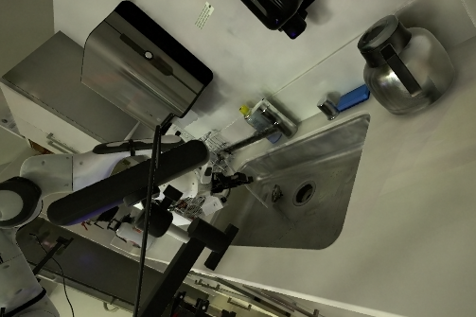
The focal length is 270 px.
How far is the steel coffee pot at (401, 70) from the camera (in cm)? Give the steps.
Real span ≈ 16.9 cm
Opposite edges: (383, 42), (434, 102)
Span in the image = √((434 - 383)² + (102 - 42)²) = 79 px
Depth = focal length · real span / span in the image = 270 · 16.9 / 79 = 57.8 cm
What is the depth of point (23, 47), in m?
1.207
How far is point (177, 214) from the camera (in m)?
1.193
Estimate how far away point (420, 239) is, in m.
0.443
